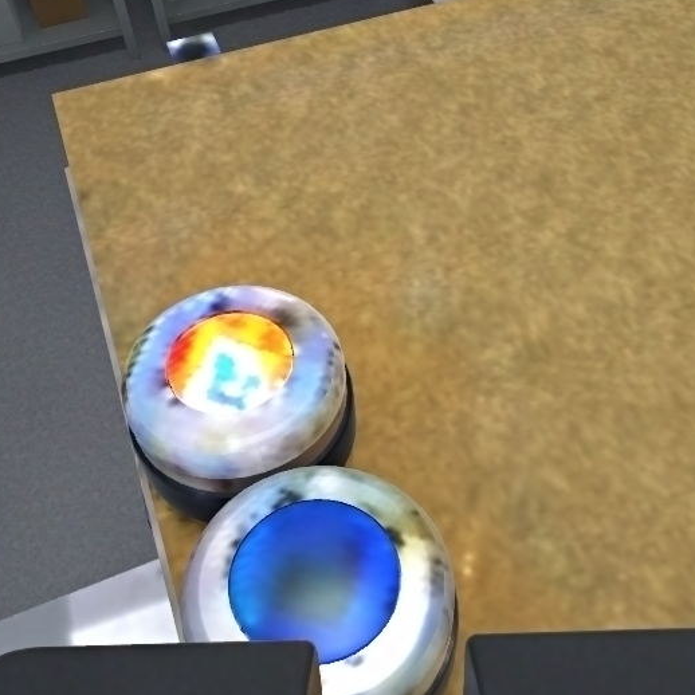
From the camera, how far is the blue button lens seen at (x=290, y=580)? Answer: 0.218 m
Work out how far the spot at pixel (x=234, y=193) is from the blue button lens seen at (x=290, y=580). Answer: 0.193 m
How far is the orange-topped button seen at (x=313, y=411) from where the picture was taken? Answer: 0.253 m
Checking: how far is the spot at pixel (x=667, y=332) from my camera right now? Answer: 0.309 m
